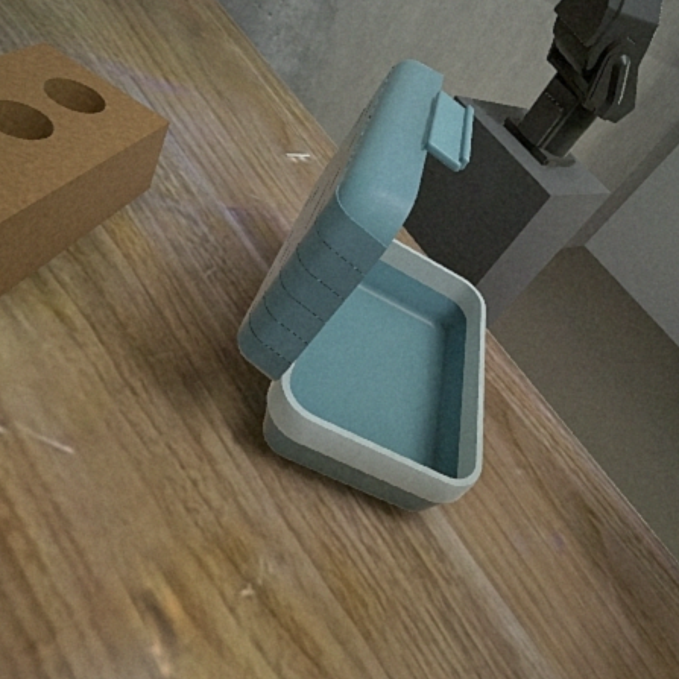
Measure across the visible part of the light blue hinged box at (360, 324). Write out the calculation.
Actual span ≈ 12.4 cm
Edges: (357, 489), (366, 104)
Apparent span = sqrt((366 - 357)^2 + (489 - 104)^2) = 385 px
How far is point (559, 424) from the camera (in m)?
0.302
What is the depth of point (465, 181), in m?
0.577
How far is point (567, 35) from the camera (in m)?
0.517
